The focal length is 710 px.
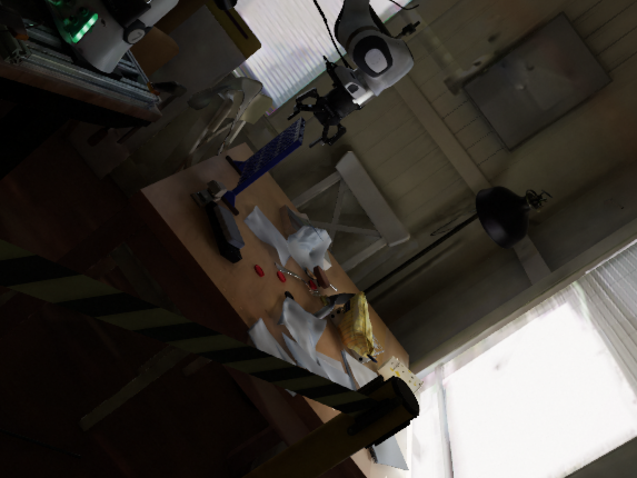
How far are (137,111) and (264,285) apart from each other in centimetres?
52.9

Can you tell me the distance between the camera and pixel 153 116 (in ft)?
5.891

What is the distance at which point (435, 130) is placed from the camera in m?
2.838

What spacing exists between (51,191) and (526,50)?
1865mm

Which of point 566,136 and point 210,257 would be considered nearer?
point 210,257

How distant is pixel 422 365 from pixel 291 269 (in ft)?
2.288

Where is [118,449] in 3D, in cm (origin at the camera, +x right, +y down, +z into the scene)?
(-58.1, 61.1, 207.0)

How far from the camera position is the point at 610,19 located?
2664mm

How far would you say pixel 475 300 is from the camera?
2.609 m

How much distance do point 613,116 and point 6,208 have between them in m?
2.230

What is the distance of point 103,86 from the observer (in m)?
1.580

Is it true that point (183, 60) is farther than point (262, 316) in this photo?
Yes

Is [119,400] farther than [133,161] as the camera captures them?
No

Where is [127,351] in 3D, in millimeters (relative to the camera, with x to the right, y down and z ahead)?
(-645, 380, 2398)

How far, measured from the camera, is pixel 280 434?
1.512 meters

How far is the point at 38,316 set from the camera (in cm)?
212.2

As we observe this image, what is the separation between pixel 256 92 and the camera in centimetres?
196.4
